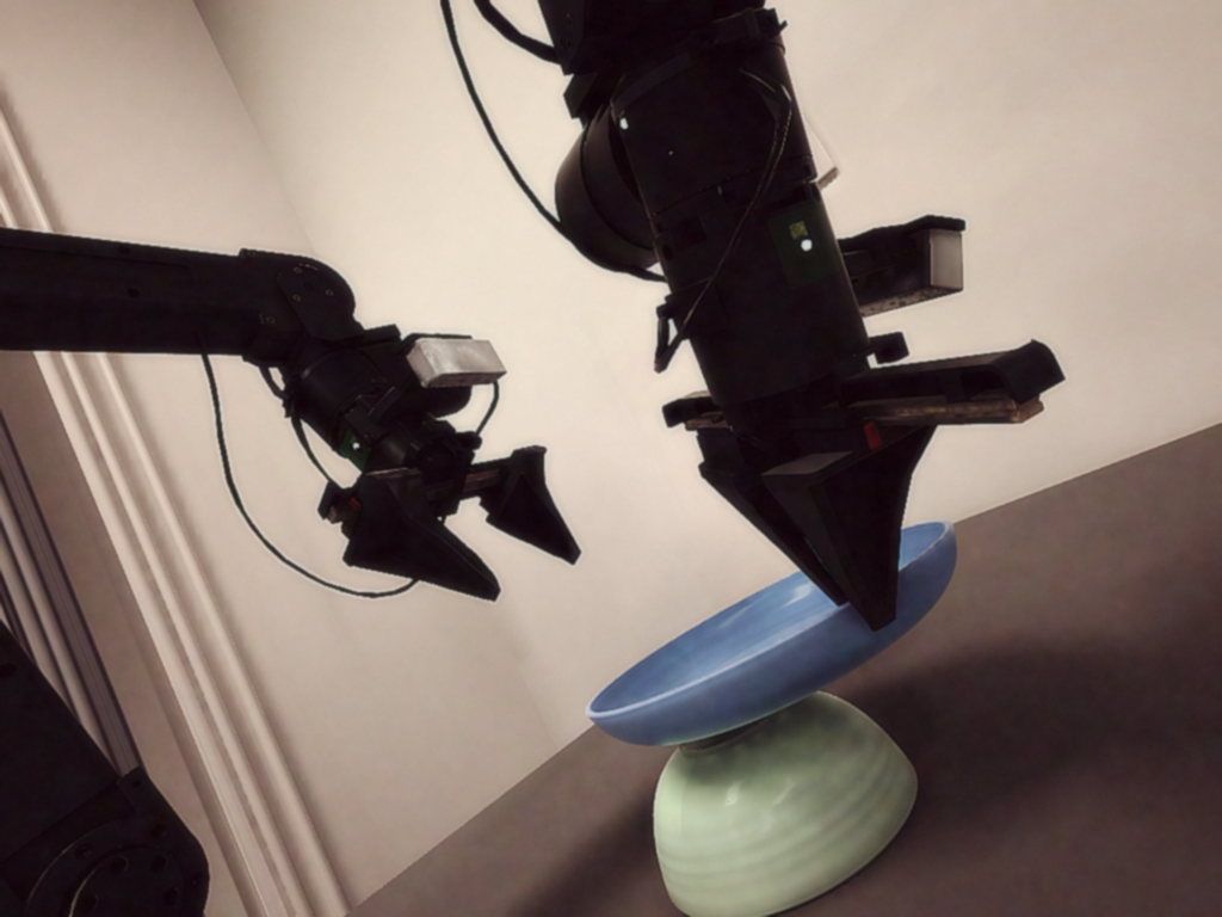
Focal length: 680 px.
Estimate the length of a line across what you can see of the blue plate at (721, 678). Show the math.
Actual span ≈ 16.2 cm
Edges: (611, 735), (957, 550)
Apparent span = √((957 − 611)² + (735 − 550)²) = 392 px
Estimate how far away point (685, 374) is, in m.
1.04
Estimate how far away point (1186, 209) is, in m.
0.63
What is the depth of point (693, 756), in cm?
32.5
